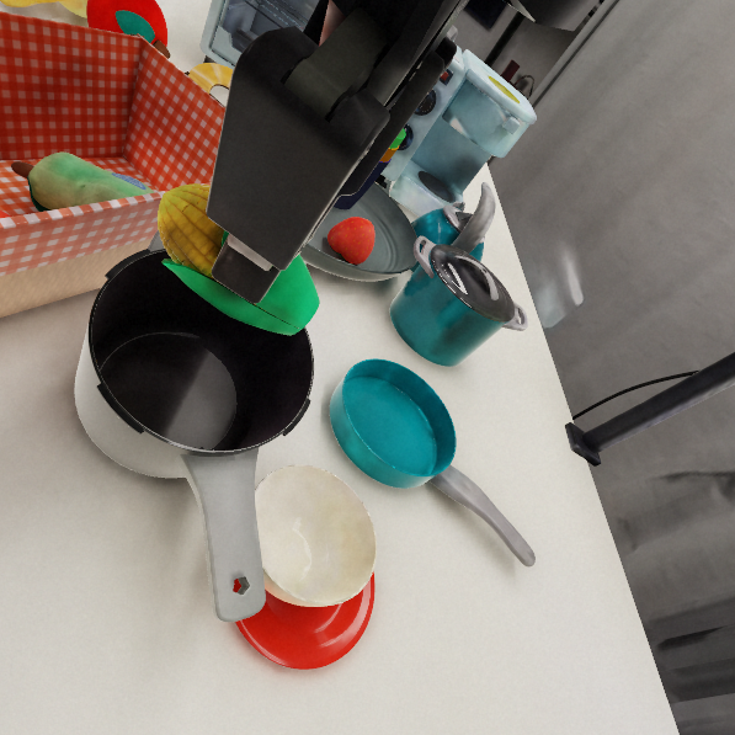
| nearest pick (the open pot at (136,372), the dark pot lid at (473,281)) | the open pot |
| the spot at (236,129) to the spot at (53,273) dist | 22.9 cm |
| farther item, the teal frying pan at (392,426) vs the spot at (236,129) | the teal frying pan at (392,426) |
| range to the teal pot at (451,329) | 45.1 cm |
| far object the red plush toy at (356,230) vs the cream round dish at (337,536) | the red plush toy |
| front-most of the spot at (53,273), the spot at (132,446) | the spot at (132,446) |
| far object the spot at (597,600) vs the spot at (708,373) | the spot at (708,373) |
| the spot at (369,317)-the spot at (62,361) closer to camera | the spot at (62,361) |
